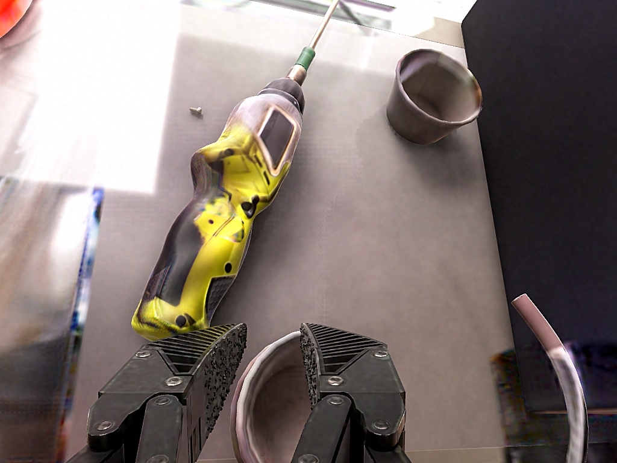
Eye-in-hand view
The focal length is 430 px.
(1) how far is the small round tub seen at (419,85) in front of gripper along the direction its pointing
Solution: 23.6 centimetres.
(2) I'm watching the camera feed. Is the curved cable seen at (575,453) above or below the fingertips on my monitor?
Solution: Below.
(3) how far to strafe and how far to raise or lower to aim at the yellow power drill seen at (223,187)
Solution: 3.8 centimetres to the left and 6.7 centimetres up.
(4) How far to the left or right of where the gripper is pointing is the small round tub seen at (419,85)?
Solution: 12.2 centimetres to the right.
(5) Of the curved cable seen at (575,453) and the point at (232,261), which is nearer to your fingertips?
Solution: The point at (232,261).
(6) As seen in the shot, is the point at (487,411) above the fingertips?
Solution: No.
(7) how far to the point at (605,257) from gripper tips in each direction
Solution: 20.3 centimetres to the right, 2.3 centimetres up and 7.7 centimetres forward.
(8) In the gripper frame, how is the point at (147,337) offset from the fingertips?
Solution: 7.8 centimetres to the left, 1.9 centimetres down and 5.1 centimetres forward.
